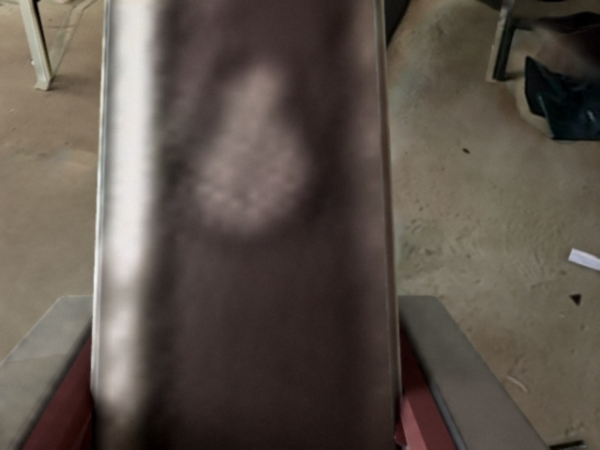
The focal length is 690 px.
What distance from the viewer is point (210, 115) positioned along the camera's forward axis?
0.06 m

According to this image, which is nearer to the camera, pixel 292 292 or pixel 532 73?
pixel 292 292

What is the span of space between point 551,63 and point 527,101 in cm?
13.4

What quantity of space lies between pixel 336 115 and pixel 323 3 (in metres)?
0.01

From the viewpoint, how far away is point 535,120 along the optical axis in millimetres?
1724

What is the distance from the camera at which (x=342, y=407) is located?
0.05m

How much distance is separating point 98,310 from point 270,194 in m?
0.02

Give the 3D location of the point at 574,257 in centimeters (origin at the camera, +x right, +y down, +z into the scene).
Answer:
(55.1, 6.5, 138.4)

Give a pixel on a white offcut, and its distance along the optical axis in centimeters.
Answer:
(578, 254), 139.1 centimeters

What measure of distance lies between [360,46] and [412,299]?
2.7 centimetres

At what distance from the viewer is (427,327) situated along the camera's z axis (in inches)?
2.52

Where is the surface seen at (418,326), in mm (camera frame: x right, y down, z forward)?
(11, 9, 64)

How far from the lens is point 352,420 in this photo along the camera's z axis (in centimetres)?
5.2

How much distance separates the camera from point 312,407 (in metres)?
0.05

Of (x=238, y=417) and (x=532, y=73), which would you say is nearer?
(x=238, y=417)

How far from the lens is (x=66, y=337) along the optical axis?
0.06m

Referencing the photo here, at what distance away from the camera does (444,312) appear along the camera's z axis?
0.222ft

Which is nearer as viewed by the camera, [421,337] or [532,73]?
[421,337]
